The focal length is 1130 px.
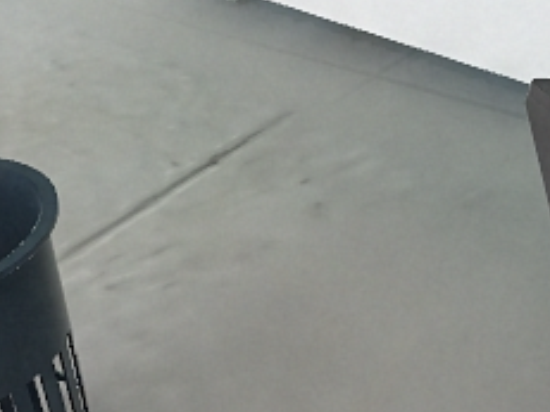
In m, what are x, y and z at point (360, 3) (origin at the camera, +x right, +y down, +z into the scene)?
(0.047, -0.108, 0.605)

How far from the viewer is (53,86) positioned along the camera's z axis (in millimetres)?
662

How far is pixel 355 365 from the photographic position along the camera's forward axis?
41.9cm

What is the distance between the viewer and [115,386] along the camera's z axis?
16.81 inches

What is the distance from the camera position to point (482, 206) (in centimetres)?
50.0

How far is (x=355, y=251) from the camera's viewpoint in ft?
1.584

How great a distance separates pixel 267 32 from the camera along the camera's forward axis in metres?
0.694

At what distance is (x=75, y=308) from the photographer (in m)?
0.473

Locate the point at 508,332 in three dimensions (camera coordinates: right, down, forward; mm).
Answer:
(89, 48, 424)

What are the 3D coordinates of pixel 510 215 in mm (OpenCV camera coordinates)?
(104, 4, 491)

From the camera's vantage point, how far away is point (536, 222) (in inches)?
19.05

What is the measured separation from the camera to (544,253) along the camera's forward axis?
464mm
